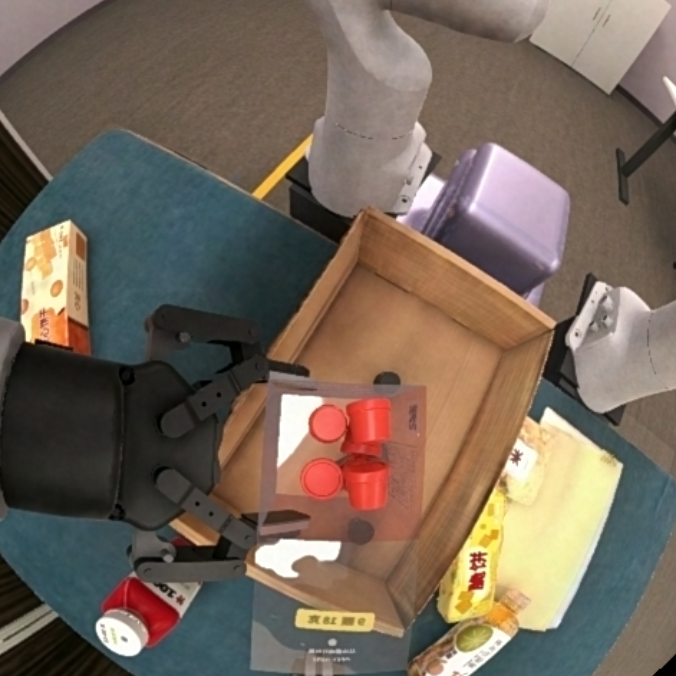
What's the camera's distance to point (17, 310)? Answer in cm. Format: JSON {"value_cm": 37.7}
Hey, which is nearer the camera, point (203, 329) or point (195, 254)? Format: JSON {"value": "point (203, 329)"}
Which one is closer up, point (111, 541) or point (10, 482)? Format: JSON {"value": "point (10, 482)"}
How far is the amber drink bottle at (452, 668) from me, looking through this camera? Answer in cm. Format: JSON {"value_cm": 28.4}
I'm wondering how far point (10, 482) is from the amber drink bottle at (452, 668). Answer in cm. Format: JSON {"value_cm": 49.2}
Check: point (480, 338) nearer than 70 centimetres to camera? Format: JSON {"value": true}
distance from point (195, 254) to point (114, 279)? Answer in cm. Format: JSON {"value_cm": 12.6}
If I drew a straight line from point (480, 338) to point (203, 329), how long would it be? Answer in cm. Format: JSON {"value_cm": 38.5}
